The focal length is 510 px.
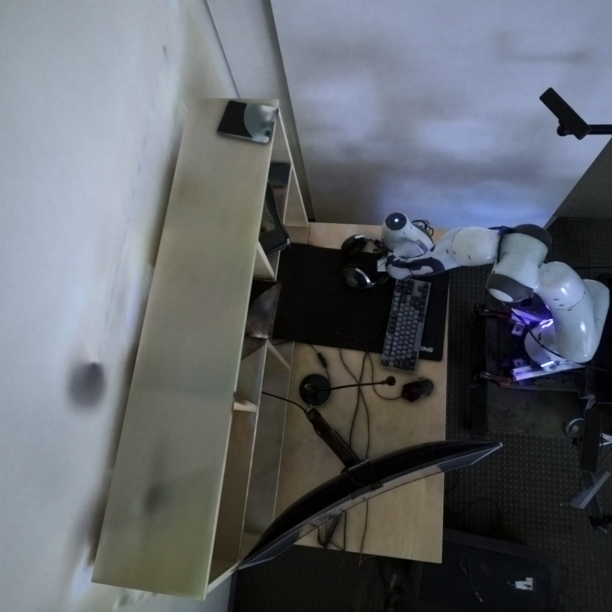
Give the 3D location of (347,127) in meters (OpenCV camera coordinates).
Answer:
(0.164, -0.708, 2.008)

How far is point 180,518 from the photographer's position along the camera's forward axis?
1.092 meters

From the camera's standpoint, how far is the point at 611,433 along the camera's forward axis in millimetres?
1756

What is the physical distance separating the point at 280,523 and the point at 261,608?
1.431 metres

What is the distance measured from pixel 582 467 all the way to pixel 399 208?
61.12 inches

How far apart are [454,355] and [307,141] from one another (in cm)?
132.0

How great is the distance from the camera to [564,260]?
2718 millimetres

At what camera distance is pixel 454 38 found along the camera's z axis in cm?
154.2

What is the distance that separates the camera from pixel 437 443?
1334 millimetres

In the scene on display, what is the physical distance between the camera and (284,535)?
4.097 feet

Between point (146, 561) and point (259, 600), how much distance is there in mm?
1587

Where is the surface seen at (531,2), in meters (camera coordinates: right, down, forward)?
(0.623, -0.837, 1.397)

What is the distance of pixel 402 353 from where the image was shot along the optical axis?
6.150ft

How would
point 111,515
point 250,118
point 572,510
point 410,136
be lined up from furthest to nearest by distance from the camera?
1. point 572,510
2. point 410,136
3. point 250,118
4. point 111,515

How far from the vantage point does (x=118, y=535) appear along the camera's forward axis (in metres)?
1.097

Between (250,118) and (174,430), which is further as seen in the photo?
(250,118)

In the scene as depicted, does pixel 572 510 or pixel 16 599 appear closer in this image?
pixel 16 599

